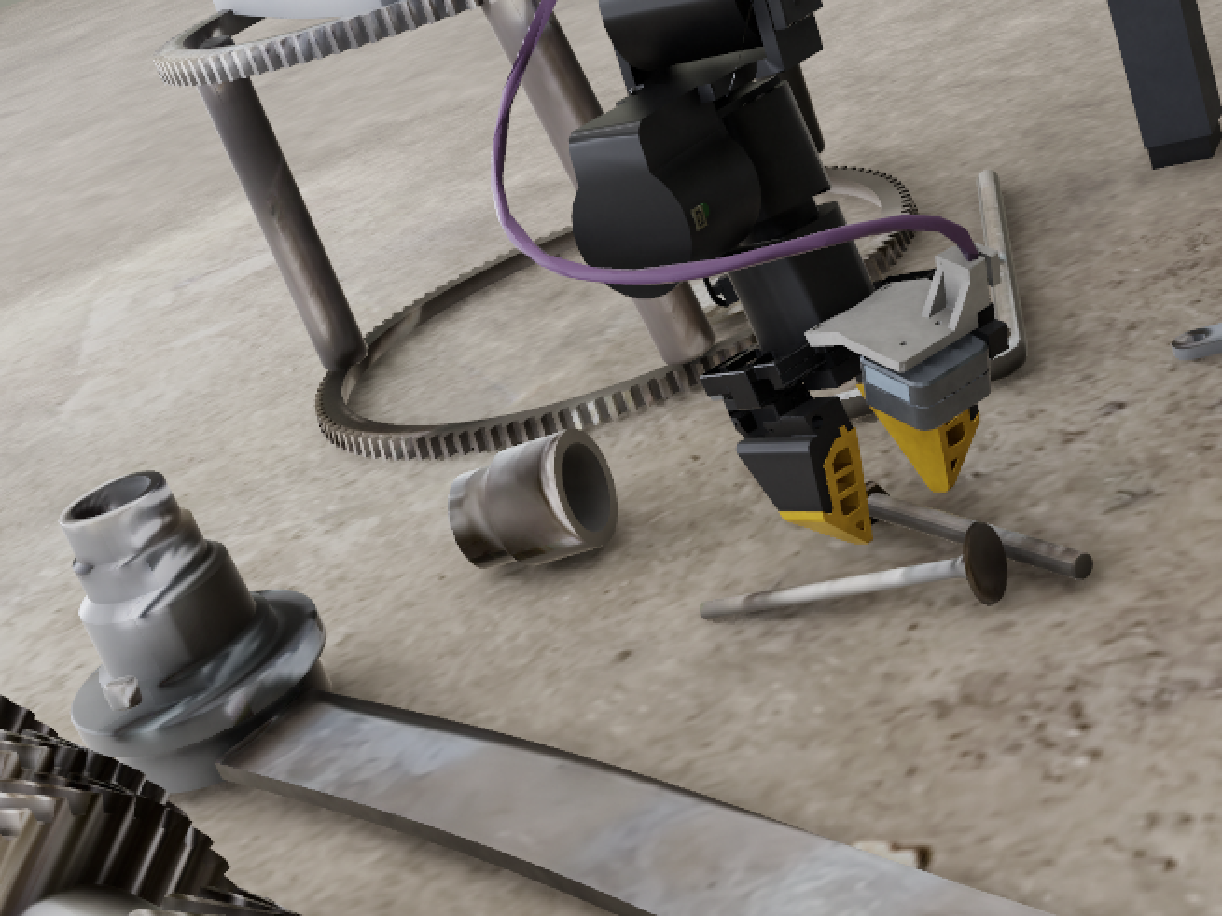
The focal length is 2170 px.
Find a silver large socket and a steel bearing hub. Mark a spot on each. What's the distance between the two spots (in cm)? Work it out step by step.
Silver large socket: at (515, 519), depth ≈ 108.1 cm
Steel bearing hub: at (191, 672), depth ≈ 98.8 cm
Difference in the image plane ≈ 15.8 cm
Depth difference = 108.1 - 98.8 = 9.3 cm
Total distance = √(difference in the image plane² + depth difference²) = √(15.8² + 9.3²) = 18.3 cm
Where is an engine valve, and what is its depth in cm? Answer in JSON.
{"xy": [980, 564], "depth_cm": 90.5}
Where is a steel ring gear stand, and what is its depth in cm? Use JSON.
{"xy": [678, 346], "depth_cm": 125.6}
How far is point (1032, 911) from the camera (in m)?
0.696
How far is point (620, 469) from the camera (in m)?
1.199
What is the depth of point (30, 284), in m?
2.215
